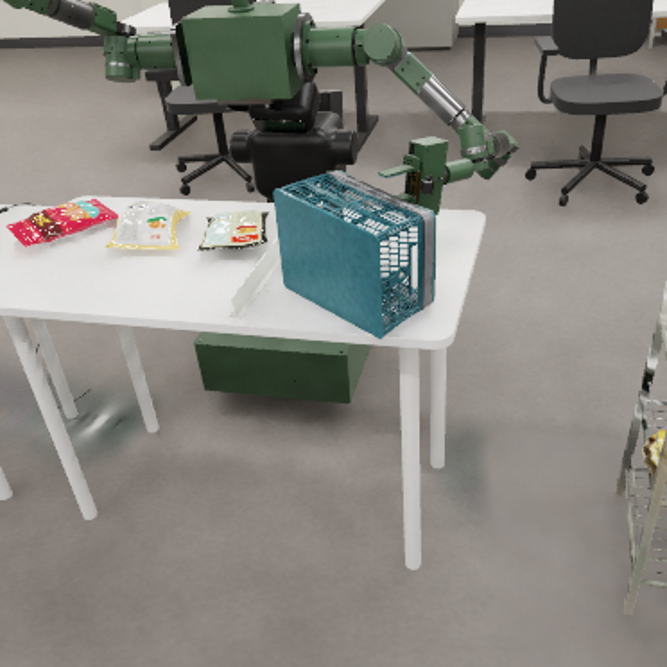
- Compared to 0.7 m, is the blue crate @ 327,250 wider? (Y/N)
- N
- What's the camera depth reading for the divider @ 239,302? Answer in m.
- about 1.48 m
- Find the distance between the yellow snack bag @ 147,217 and the camera. Answer in m.
- about 1.78 m
- How distant is the yellow snack bag @ 147,217 from the blue crate @ 327,250? Answer in m.
- about 0.60 m
